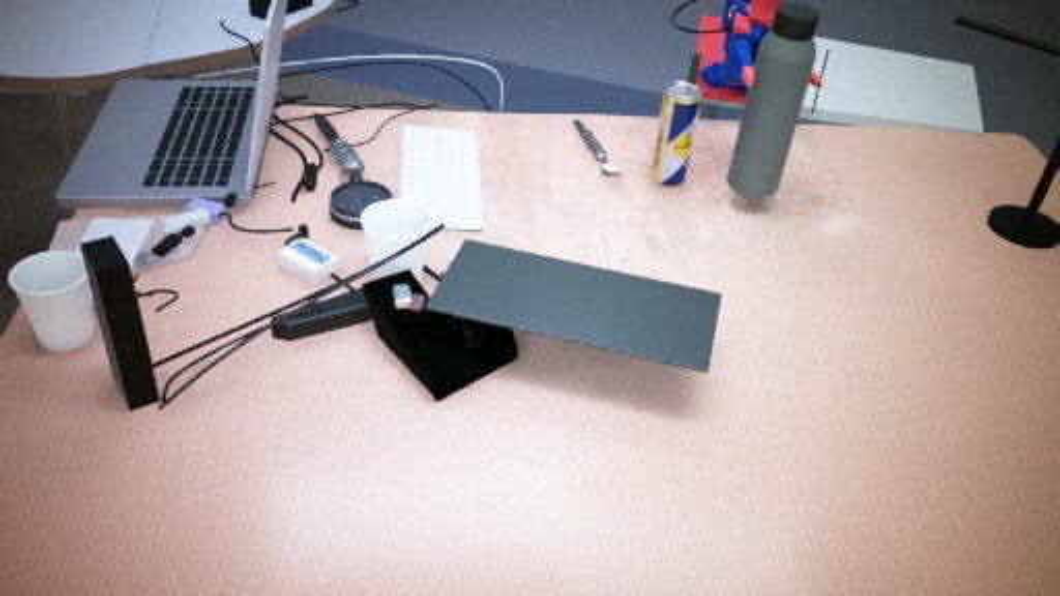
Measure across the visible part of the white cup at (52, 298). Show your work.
Real size: about 10.6 cm
Endpoints: (41, 252), (66, 350)
Size in pixels = sqrt((66 - 41)^2 + (350 - 252)^2) = 101 px
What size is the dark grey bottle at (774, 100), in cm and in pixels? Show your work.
Real size: about 22.1 cm
Endpoints: (751, 196), (790, 39)
Size in pixels = sqrt((790 - 751)^2 + (196 - 39)^2) = 162 px
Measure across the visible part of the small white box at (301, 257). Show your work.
Real size: about 6.3 cm
Endpoints: (286, 248), (329, 273)
Size in pixels = sqrt((329 - 286)^2 + (273 - 248)^2) = 50 px
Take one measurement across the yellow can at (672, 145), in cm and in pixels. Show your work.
Real size: about 14.9 cm
Endpoints: (664, 188), (685, 83)
Size in pixels = sqrt((685 - 664)^2 + (188 - 83)^2) = 107 px
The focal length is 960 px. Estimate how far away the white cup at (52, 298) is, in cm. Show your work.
Depth = focal length * real size / size in pixels = 960 * 10.6 / 101 = 100.8 cm
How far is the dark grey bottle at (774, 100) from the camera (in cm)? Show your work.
Depth = focal length * real size / size in pixels = 960 * 22.1 / 162 = 131.0 cm
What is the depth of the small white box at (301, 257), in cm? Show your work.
Depth = focal length * real size / size in pixels = 960 * 6.3 / 50 = 121.0 cm
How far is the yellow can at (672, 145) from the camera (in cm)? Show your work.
Depth = focal length * real size / size in pixels = 960 * 14.9 / 107 = 133.7 cm
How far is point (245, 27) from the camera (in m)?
1.81
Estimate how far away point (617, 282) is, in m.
1.07
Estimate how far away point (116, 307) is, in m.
0.90
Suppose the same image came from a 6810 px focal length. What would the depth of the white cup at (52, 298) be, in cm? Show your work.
Depth = focal length * real size / size in pixels = 6810 * 10.6 / 101 = 714.7 cm
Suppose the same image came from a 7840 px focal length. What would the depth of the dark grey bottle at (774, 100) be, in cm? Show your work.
Depth = focal length * real size / size in pixels = 7840 * 22.1 / 162 = 1069.5 cm
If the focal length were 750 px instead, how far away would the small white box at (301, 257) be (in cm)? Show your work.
Depth = focal length * real size / size in pixels = 750 * 6.3 / 50 = 94.5 cm
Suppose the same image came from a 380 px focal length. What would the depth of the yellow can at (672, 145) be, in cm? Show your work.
Depth = focal length * real size / size in pixels = 380 * 14.9 / 107 = 52.9 cm
